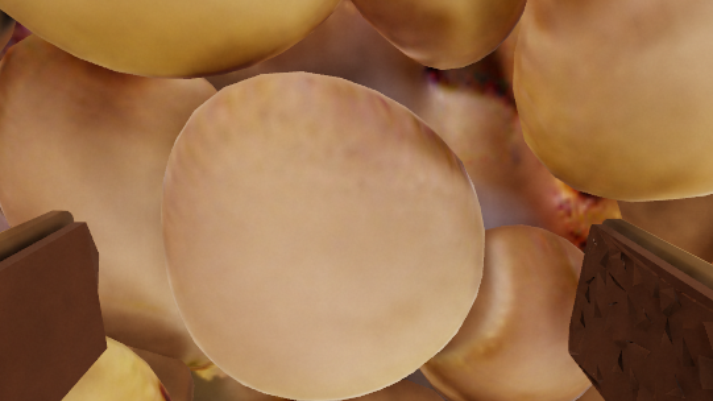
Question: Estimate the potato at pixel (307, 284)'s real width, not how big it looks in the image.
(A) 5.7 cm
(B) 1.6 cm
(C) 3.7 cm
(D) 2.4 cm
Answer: (A)

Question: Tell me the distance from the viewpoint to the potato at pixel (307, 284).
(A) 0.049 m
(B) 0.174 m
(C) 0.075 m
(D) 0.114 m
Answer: (C)

